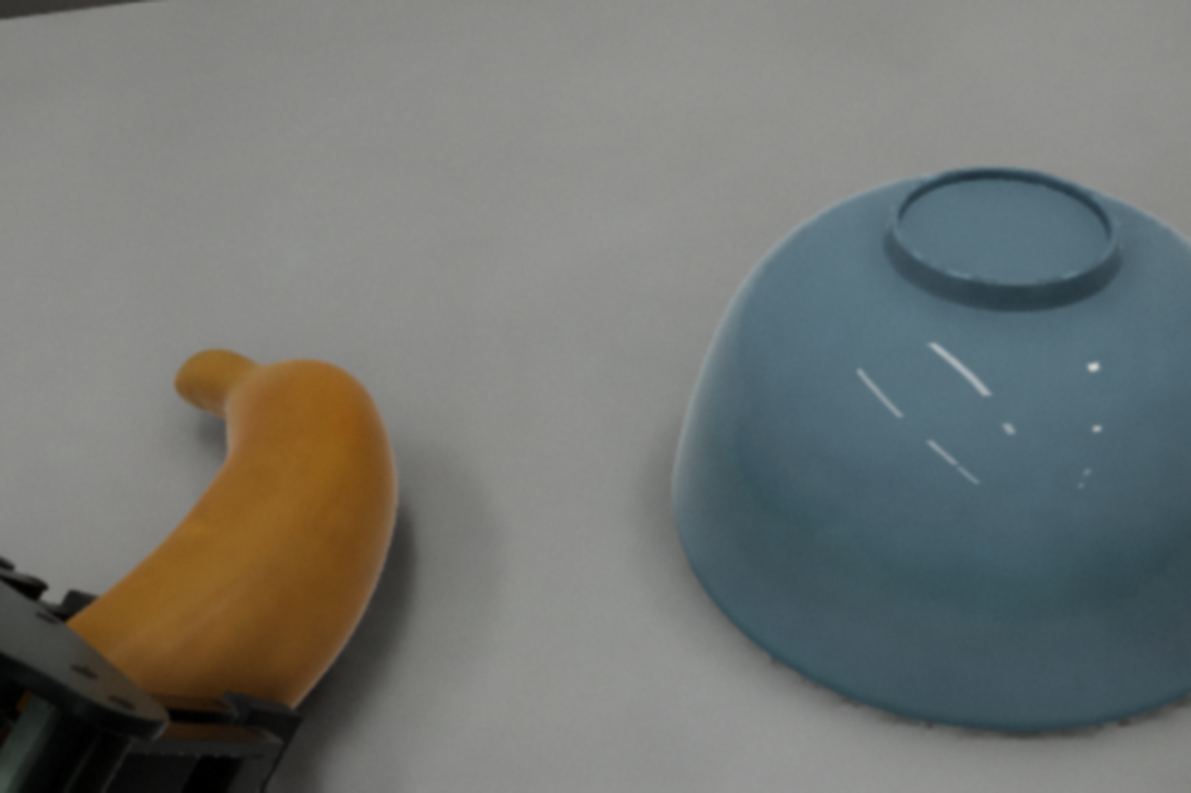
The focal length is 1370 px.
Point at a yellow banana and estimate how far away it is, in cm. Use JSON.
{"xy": [303, 539], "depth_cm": 27.0}
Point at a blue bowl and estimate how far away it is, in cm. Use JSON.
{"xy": [1077, 537], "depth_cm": 26.0}
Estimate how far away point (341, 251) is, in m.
0.431
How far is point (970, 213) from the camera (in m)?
0.297
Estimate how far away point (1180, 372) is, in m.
0.269
